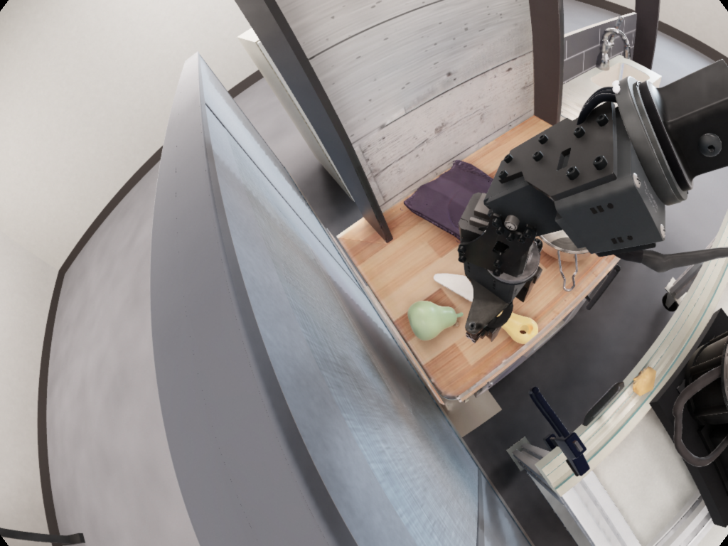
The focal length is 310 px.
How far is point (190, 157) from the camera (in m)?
0.225
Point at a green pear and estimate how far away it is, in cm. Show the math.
Position in the image: (430, 317)
Endpoints: (423, 300), (442, 329)
Size in the image = √((442 - 423)² + (329 - 300)²) = 35 px
Physical size ≈ 3.5 cm
Distance from the camera = focal length · physical size / size in the image = 310 · 3.5 / 35 = 31.0 cm
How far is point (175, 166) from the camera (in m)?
0.231
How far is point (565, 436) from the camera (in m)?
0.195
